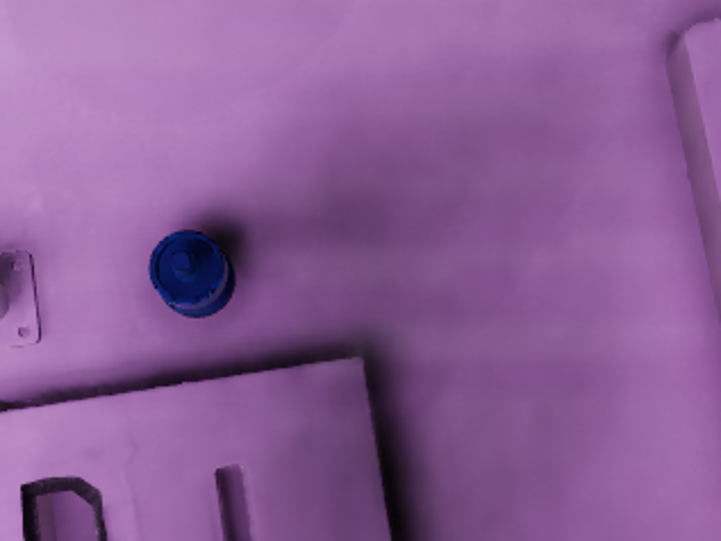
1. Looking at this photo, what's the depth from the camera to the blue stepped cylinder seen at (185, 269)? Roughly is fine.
About 20 centimeters.
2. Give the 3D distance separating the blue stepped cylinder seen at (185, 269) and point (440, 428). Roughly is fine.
About 5 centimeters.
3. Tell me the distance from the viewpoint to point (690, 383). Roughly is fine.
About 21 centimeters.
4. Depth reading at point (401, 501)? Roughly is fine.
About 21 centimeters.
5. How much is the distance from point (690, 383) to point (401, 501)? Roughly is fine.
About 6 centimeters.
